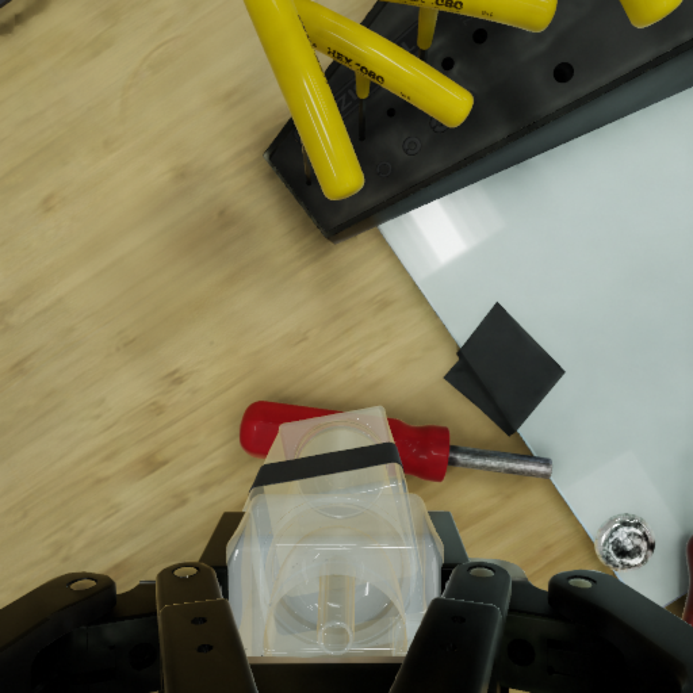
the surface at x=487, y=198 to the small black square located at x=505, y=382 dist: 9.3 cm
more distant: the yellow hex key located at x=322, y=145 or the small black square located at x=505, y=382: the small black square
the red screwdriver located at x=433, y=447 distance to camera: 34.0 cm
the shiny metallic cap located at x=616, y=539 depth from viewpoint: 36.1 cm
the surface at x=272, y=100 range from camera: 35.7 cm
